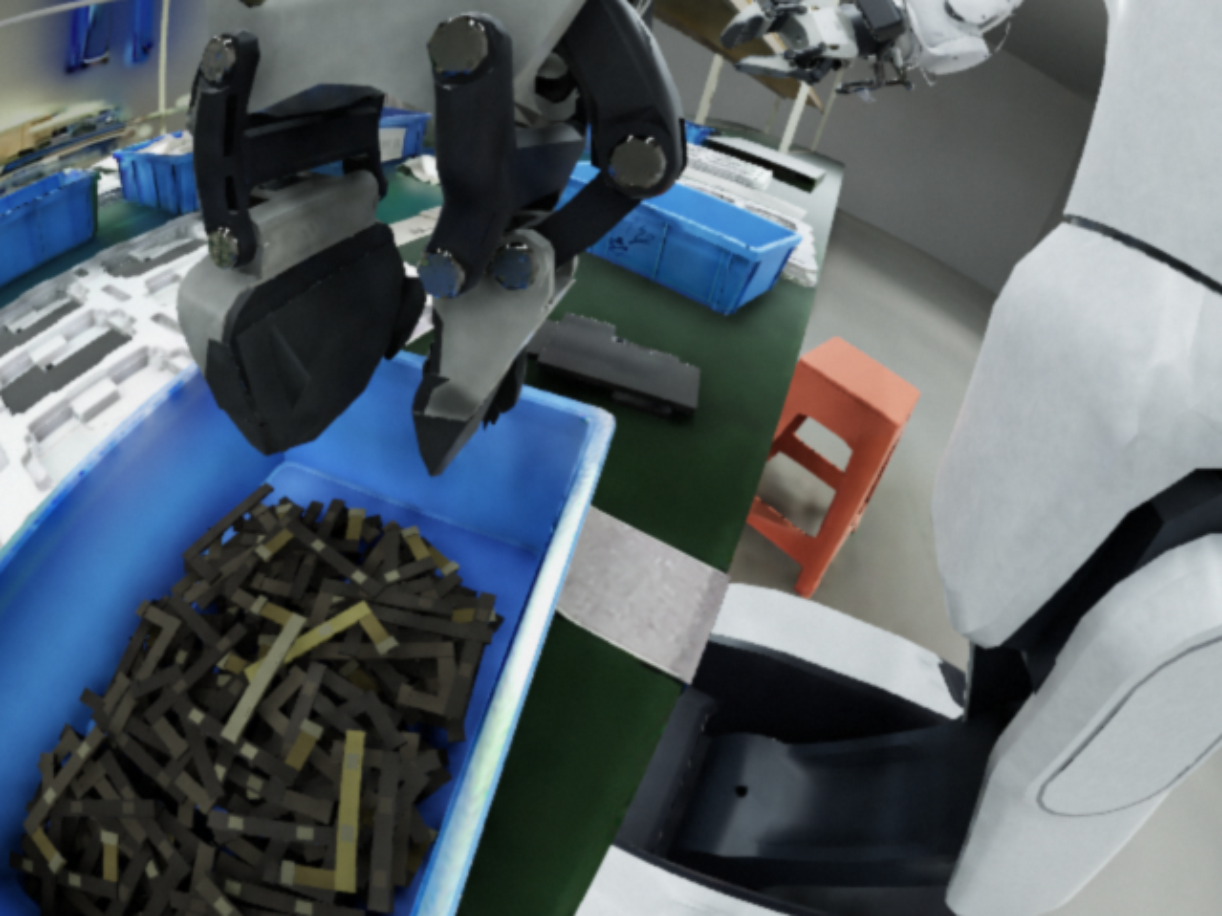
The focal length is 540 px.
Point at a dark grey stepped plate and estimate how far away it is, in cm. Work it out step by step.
Location: (635, 373)
Edge pixels: (550, 339), (699, 383)
Apparent span = √((699 − 550)² + (383 − 339)²) = 155 px
Actual span ≈ 8.2 cm
Distance = focal length × actual span / apparent span = 540 × 8.2 / 155 = 28.6 cm
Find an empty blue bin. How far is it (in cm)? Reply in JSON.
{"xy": [71, 209], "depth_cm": 26.4}
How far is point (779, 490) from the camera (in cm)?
142.7
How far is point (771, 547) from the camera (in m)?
1.259
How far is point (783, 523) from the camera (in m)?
1.146
